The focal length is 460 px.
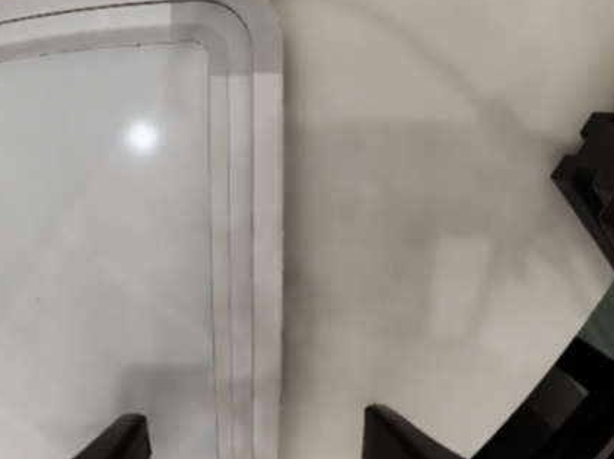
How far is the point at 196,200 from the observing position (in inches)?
4.20

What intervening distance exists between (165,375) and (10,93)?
0.09 metres

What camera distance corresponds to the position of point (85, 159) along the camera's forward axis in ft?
0.33

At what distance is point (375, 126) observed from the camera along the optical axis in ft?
0.40

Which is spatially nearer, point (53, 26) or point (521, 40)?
point (53, 26)

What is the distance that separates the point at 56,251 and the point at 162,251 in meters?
0.03

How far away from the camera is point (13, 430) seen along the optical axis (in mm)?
108

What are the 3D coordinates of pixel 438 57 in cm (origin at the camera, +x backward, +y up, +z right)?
(-12.1, 4.9, 3.8)

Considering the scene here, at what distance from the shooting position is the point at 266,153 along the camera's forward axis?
103 mm

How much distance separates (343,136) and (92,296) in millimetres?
78

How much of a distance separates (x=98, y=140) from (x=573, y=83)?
0.14m

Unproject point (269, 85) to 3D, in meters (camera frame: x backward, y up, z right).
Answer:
(-0.101, 0.033, -0.008)

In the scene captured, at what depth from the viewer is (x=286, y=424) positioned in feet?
0.43

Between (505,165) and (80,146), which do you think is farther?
(505,165)

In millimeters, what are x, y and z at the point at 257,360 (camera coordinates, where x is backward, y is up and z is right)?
(-110, -33, -12)

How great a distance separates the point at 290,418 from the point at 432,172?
8.3cm

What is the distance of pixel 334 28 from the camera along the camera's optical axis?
116 millimetres

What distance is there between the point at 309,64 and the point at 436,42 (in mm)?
38

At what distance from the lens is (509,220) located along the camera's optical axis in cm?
13.1

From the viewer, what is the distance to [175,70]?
0.10 meters

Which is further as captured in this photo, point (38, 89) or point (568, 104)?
point (568, 104)
